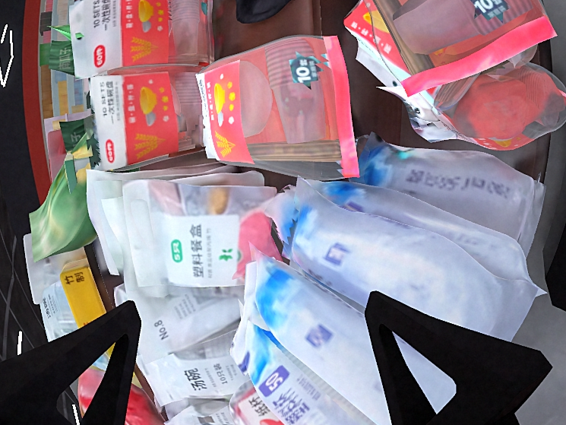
Which has the lower depth value, the tableware packet at pixel x=521, y=96 or the spot at pixel x=388, y=309?
The spot at pixel x=388, y=309.
Looking at this photo, what's the depth of the spot at pixel x=134, y=42? A rough figure will do.
30 cm.
Depth estimate for the spot at pixel x=390, y=385, please. A rough figure will do.
9 cm.
Work out how far the spot at pixel x=396, y=276 is from the camera's viewpoint. A rough figure will do.
19 cm.
What's the spatial distance between the tableware packet at pixel x=521, y=96 and the spot at pixel x=133, y=278? A rough figure will do.
56 cm.
At what distance from the camera does the spot at pixel x=133, y=278 appear? A rough figure will do.
36 cm.
Along the viewing direction, how far away is the spot at pixel x=475, y=194? A rough figure will do.
23 cm.
